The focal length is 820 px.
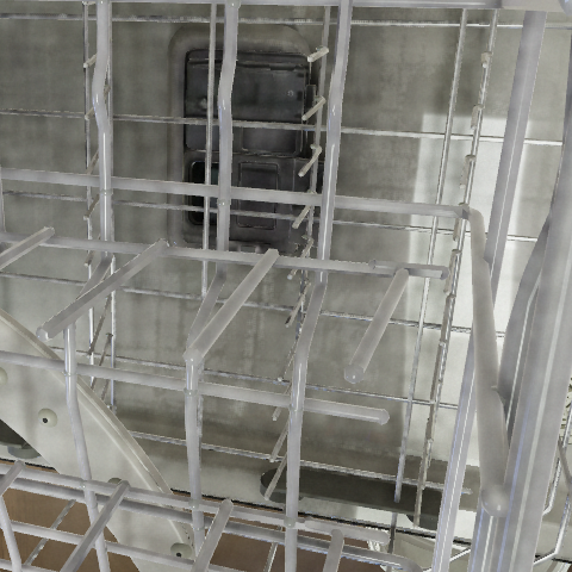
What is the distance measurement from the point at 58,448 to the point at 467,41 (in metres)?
0.399

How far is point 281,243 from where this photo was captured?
63.3cm

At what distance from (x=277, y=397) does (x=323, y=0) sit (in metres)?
0.115

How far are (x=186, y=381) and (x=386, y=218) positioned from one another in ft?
1.305

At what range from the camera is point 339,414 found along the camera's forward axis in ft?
0.805

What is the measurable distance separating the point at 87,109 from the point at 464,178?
262mm

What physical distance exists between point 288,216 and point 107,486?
32.1 cm

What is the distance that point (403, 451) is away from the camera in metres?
0.605

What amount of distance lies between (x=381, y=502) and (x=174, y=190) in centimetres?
41.3

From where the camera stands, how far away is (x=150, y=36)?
62.8 centimetres

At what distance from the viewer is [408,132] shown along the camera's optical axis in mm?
541

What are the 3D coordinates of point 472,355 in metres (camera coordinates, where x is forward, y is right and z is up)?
(0.210, 0.045, -0.017)

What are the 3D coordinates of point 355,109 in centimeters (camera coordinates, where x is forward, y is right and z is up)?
(60.8, 4.7, 12.5)

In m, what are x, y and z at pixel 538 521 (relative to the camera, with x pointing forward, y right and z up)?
(0.107, 0.031, -0.030)

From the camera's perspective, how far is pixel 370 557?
276 millimetres

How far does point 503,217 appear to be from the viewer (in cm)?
19.9

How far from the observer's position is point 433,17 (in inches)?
22.88

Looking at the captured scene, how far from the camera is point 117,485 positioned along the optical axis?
277mm
